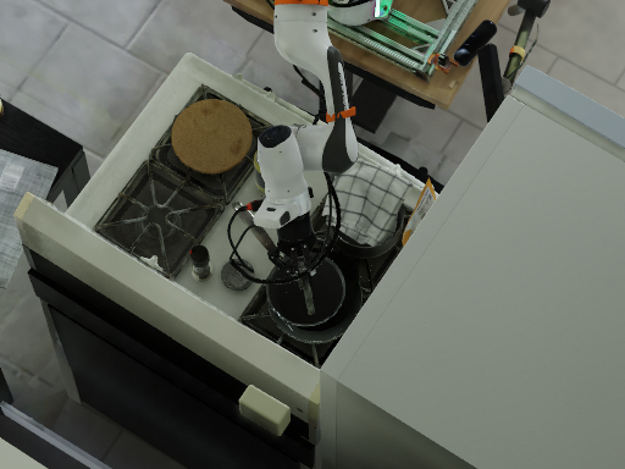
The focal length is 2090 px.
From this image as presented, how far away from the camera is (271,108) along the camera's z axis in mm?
4733

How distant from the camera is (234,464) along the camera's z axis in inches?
196.14

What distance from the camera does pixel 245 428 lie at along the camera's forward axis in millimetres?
4634

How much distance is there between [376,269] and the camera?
4.613m

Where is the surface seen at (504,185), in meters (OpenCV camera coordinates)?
(0.367, -0.094, 3.986)

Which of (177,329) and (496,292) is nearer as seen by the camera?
(496,292)

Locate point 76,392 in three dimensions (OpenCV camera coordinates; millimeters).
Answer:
(-603, 403, 5330)

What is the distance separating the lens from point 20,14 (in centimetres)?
586.0

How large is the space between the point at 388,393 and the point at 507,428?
225mm

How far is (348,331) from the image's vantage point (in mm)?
3879

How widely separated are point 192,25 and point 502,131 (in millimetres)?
1985

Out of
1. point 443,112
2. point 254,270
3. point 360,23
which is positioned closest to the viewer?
point 254,270

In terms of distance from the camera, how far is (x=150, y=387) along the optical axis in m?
4.827

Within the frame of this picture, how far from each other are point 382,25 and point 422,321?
1.302 meters

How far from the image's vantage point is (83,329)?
15.528 ft

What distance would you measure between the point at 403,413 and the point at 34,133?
1.471 m

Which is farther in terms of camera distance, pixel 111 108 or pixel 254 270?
pixel 111 108
